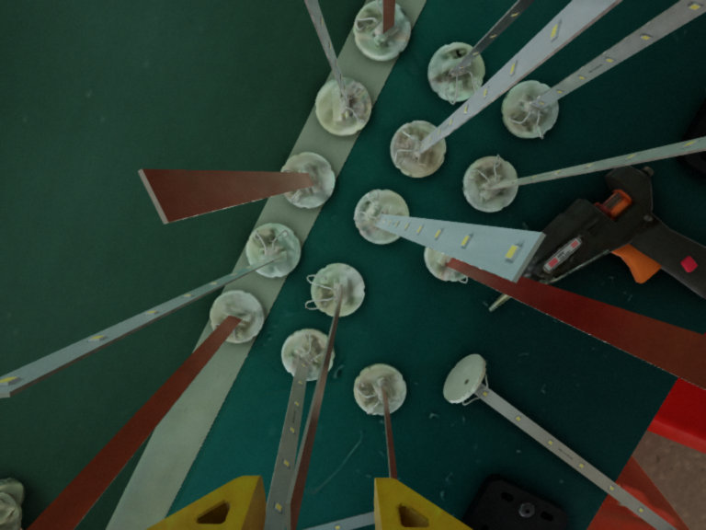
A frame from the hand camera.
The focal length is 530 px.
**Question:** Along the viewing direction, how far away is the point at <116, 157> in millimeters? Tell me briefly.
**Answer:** 393 mm from the camera.

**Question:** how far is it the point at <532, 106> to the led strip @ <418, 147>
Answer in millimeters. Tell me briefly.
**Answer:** Estimated: 84 mm.

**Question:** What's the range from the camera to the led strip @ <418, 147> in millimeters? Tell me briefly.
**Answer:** Around 373 mm.

